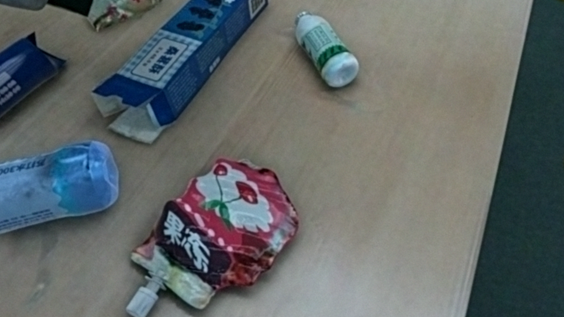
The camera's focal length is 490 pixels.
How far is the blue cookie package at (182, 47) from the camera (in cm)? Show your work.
Real size ≈ 7.2 cm
Opposite edges: (162, 26), (209, 76)
Size in the image = sqrt((209 - 162)^2 + (76 - 26)^2) = 69 px
Depth = focal length * real size / size in the image = 490 * 7.2 / 69 = 51.1 cm
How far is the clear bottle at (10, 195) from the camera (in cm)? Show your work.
Real size ≈ 5.4 cm
Opposite edges: (2, 162), (18, 228)
Size in the image = sqrt((18 - 2)^2 + (228 - 162)^2) = 68 px
Depth = focal length * real size / size in the image = 490 * 5.4 / 68 = 38.9 cm
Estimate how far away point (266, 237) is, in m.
0.395
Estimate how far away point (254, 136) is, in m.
0.490
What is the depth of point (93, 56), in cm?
55.7
